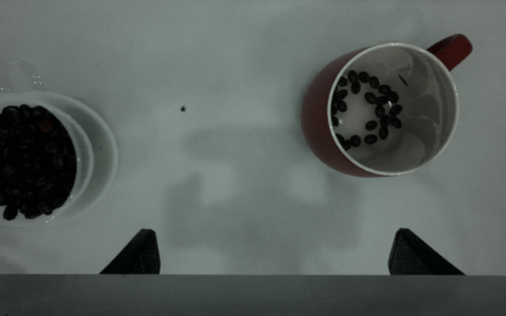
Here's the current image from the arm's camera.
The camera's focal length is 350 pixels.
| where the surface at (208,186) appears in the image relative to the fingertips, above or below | Above |
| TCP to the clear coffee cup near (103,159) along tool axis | 10 centimeters |
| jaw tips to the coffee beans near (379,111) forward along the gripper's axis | 15 centimeters |
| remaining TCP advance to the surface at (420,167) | 7 centimeters |
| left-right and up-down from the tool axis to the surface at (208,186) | 5 centimeters to the left; 6 centimeters down |
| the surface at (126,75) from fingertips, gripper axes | 12 centimeters to the left; 2 centimeters up; 18 centimeters forward |
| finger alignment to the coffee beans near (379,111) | 9 centimeters to the right; 0 centimeters up |
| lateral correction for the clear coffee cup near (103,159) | Left |
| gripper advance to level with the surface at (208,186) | 14 centimeters |
